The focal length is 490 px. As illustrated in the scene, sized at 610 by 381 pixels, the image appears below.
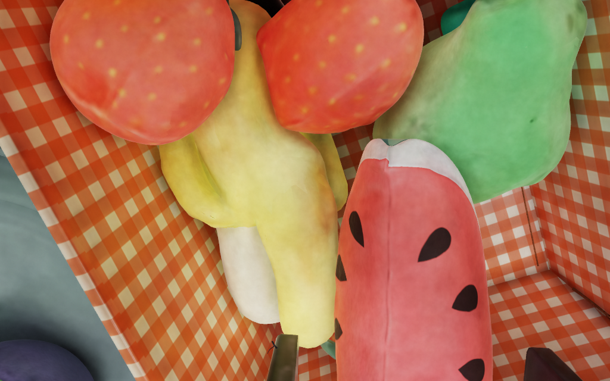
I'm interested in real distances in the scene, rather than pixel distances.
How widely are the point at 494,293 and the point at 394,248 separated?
10.9 cm

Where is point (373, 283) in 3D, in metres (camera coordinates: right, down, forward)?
(0.021, 0.028, 0.149)

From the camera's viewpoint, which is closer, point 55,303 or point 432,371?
point 432,371

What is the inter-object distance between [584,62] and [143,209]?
0.152m

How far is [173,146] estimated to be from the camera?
0.582 ft

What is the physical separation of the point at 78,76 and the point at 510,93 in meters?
0.122

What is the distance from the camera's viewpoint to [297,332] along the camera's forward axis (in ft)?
0.606

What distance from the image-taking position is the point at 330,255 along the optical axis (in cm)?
17.7

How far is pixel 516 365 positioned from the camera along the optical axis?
0.641 ft

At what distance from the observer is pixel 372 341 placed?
5.89 inches

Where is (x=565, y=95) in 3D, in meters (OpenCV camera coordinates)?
(0.079, -0.029, 0.149)

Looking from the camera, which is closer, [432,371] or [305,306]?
[432,371]

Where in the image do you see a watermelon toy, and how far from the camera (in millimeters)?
(433, 287), 144 millimeters

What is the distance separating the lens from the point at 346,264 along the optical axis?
0.527 ft

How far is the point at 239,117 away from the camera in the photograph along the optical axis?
0.528 feet

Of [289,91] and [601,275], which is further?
[601,275]

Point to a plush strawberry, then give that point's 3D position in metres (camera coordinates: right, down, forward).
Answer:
(347, 65), at (0.012, -0.036, 0.142)

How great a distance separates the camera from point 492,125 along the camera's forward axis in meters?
0.148

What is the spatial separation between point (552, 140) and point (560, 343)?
9.1 centimetres
